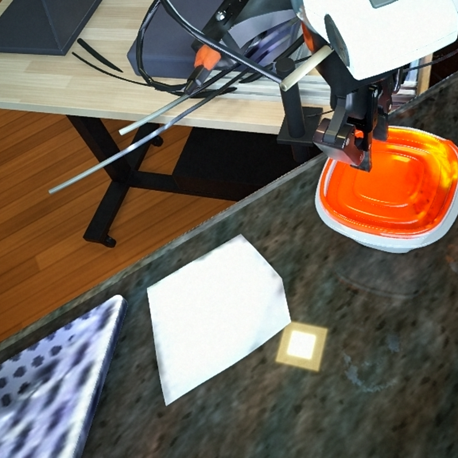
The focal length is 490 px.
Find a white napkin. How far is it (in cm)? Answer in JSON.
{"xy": [196, 300], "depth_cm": 65.6}
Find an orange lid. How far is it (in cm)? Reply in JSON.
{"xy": [391, 203], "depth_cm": 57.1}
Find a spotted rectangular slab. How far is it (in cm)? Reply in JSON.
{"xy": [28, 394], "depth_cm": 60.8}
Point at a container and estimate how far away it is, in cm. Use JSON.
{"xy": [424, 240], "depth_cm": 54.7}
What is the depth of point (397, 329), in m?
0.588
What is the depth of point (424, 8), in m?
0.273
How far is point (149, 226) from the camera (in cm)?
189.3
